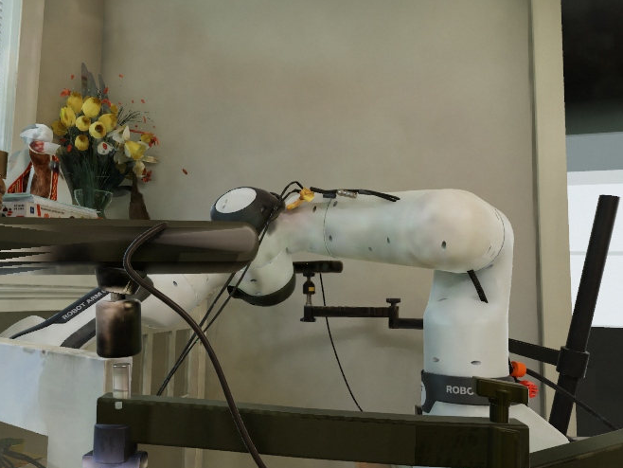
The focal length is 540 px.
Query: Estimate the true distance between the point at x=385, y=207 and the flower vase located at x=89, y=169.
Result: 1.06 metres
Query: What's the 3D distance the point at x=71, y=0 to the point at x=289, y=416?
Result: 1.74 metres
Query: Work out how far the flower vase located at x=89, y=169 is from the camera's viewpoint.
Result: 1.53 metres
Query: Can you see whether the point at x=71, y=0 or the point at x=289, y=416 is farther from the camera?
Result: the point at x=71, y=0
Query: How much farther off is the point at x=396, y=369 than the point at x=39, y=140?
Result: 0.29 metres
